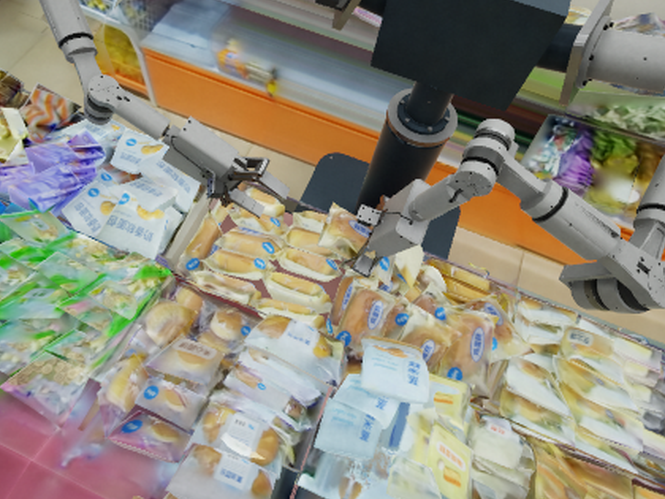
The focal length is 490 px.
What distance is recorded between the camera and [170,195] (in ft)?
2.989

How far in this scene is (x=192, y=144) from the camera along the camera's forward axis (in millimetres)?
723

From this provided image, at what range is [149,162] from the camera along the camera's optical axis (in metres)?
0.919

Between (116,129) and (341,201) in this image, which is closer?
(116,129)

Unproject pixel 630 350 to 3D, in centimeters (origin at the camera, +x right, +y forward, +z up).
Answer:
(58.2, 103.6, -19.5)

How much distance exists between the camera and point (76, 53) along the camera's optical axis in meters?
0.720

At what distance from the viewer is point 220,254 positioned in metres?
0.987

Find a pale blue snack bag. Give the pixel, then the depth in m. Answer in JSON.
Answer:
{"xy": [344, 423], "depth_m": 0.644}

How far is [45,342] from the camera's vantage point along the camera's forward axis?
2.552ft

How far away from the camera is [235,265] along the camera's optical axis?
3.214 ft

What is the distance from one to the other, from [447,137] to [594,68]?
331 mm

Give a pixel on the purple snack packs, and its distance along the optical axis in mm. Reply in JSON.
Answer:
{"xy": [35, 203], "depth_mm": 851}

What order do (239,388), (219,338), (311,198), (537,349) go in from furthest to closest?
(311,198) > (537,349) > (219,338) > (239,388)

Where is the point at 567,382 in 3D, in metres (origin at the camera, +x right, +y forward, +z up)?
(0.420, 0.945, -0.237)

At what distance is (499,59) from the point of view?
849 millimetres

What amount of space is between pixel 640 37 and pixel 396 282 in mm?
574

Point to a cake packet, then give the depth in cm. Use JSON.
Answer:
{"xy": [526, 374], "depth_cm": 90.2}

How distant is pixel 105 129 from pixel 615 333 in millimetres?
1147

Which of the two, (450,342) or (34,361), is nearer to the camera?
(34,361)

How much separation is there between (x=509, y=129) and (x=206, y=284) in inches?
24.01
